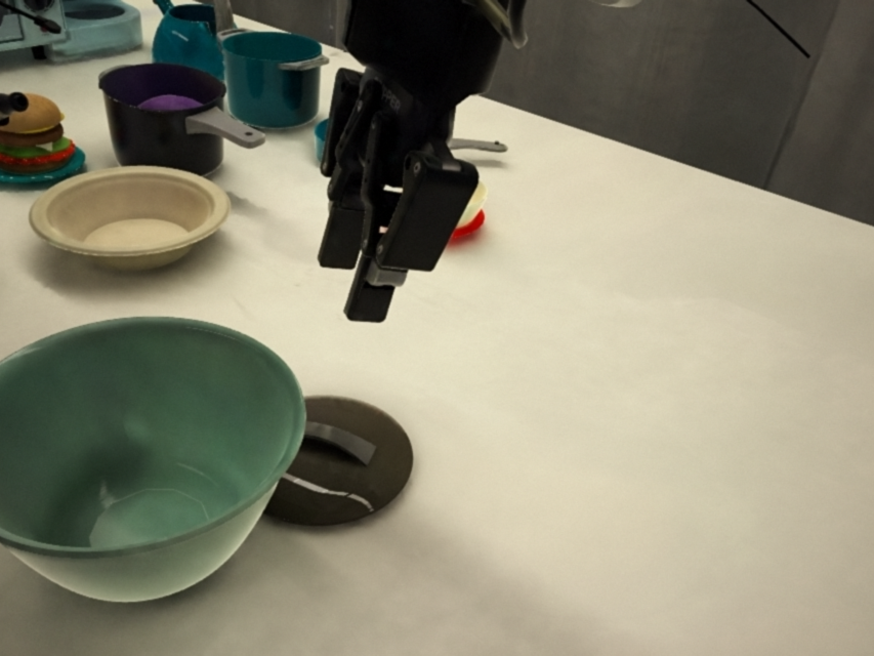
Prompt: Looking at this photo, what's the depth of the mint green bowl at (90, 497), in cm? Round it. Spell it out.
Response: Forty-five centimetres

Prompt: The teal pot at (280, 91): how wide, in cm? Round it. Spell it out.
Response: Eleven centimetres

Prompt: How far back from the lens is the teal pot at (280, 91), in cm? Round it. Spell it out.
Response: Ninety centimetres

Prompt: How far is the beige bowl at (150, 233) from me, looking through this camera, in cm? Round it. Spell it out.
Response: Seventy-one centimetres

Prompt: Could you tell me how far apart the teal pot at (280, 91) and the mint green bowl at (90, 497) really are, in cm? Round it. Spell it out.
Response: Fifty-seven centimetres

